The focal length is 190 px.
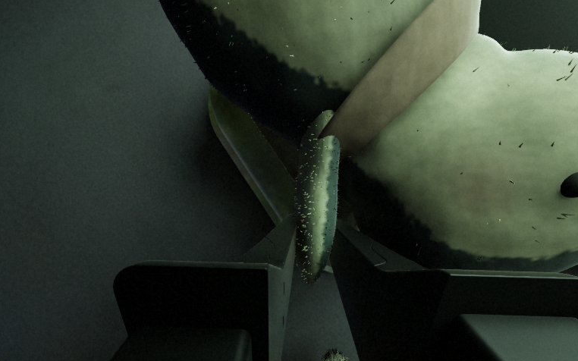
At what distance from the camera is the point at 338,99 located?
0.213ft

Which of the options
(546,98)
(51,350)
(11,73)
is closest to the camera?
(546,98)

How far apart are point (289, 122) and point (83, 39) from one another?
324 millimetres

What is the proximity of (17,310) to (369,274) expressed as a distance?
365mm

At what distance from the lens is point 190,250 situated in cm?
20.5

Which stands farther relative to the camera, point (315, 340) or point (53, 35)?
point (53, 35)

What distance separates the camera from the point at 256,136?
0.16m

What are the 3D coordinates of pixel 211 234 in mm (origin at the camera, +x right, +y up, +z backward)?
(-87, -60, -207)

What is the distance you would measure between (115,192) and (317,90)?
257mm

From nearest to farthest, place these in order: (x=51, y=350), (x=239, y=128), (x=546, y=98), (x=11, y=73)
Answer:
1. (x=546, y=98)
2. (x=239, y=128)
3. (x=51, y=350)
4. (x=11, y=73)

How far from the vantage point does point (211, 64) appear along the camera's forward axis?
7.8cm

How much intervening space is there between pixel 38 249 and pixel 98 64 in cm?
22.1

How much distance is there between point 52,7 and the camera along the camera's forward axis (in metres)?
0.23

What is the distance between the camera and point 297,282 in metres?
0.20

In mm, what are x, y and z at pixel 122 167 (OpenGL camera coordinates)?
(-191, 15, -213)

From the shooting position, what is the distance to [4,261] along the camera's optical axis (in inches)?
8.00

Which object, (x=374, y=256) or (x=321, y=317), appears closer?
(x=374, y=256)

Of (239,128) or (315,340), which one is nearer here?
(239,128)

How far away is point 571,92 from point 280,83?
8.1 centimetres

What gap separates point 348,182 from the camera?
0.08 meters

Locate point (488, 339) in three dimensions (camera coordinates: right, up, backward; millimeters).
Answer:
(33, -26, -31)

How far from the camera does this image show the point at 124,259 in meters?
0.20

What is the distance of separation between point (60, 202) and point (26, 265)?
75 mm
